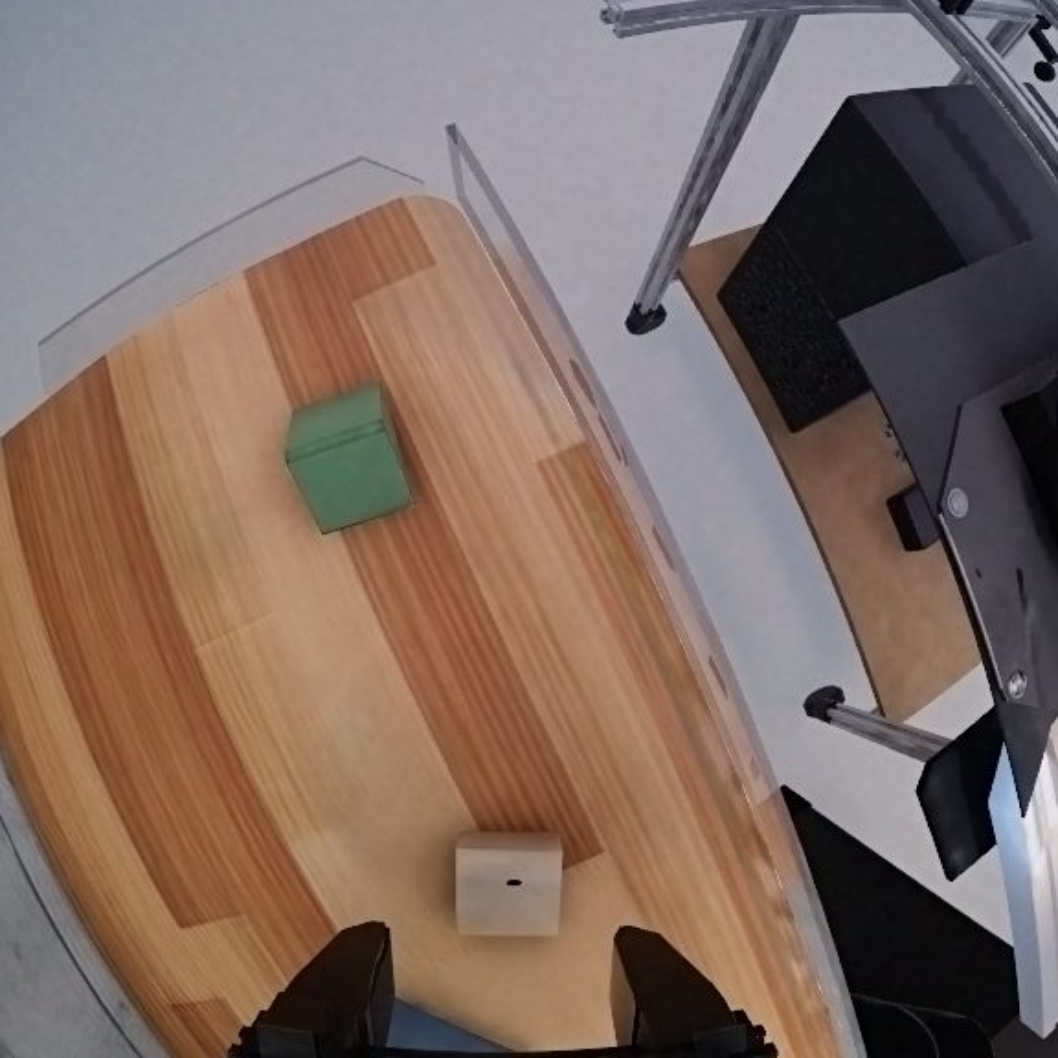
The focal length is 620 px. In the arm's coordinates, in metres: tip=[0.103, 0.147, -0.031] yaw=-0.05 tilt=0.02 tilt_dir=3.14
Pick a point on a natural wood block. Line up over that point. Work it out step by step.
Natural wood block: at (524, 869)
Spot straight below the gripper: (503, 902)
Error right in the picture ~ 0.006 m
Error up in the picture ~ 0.010 m
Picture right, in the arm's axes = (cos(yaw), sin(yaw)) = (cos(-0.05), sin(-0.05)) = (0.999, -0.050)
Picture up, in the arm's axes = (-sin(yaw), cos(yaw)) = (0.050, 0.999)
Move = error right * picture right + error up * picture up = 0.006 * (0.999, -0.050) + 0.010 * (0.050, 0.999) = (0.006, 0.010) m
New position = tip + move = (0.103, 0.147) + (0.006, 0.010) = (0.109, 0.157) m
Distance to move = sqrt(0.006**2 + 0.010**2) = 0.012 m
Lined up to begin with (within 0.02 m)? 0.012 < 0.02, so yes
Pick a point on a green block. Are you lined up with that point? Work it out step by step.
Green block: at (366, 474)
Spot straight below the gripper: (503, 902)
Error right in the picture ~ -0.037 m
Error up in the picture ~ 0.121 m
Picture right, in the arm's axes = (cos(yaw), sin(yaw)) = (cos(-0.05), sin(-0.05)) = (0.999, -0.050)
Picture up, in the arm's axes = (-sin(yaw), cos(yaw)) = (0.050, 0.999)
Move = error right * picture right + error up * picture up = -0.037 * (0.999, -0.050) + 0.121 * (0.050, 0.999) = (-0.031, 0.123) m
New position = tip + move = (0.103, 0.147) + (-0.031, 0.123) = (0.072, 0.270) m
Distance to move = sqrt((-0.031)**2 + 0.123**2) = 0.127 m
Lined up (within 0.02 m)? 0.127 >= 0.02, so no
